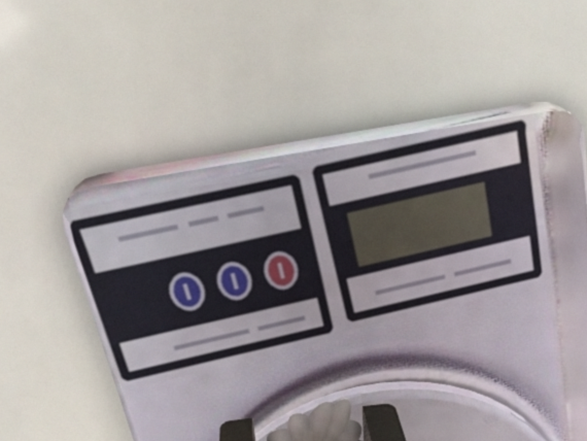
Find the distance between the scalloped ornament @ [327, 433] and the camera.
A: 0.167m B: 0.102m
A: 0.167m
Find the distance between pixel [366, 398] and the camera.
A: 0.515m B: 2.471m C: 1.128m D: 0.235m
D: 0.235m
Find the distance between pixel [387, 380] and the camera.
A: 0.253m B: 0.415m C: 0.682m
A: 0.253m
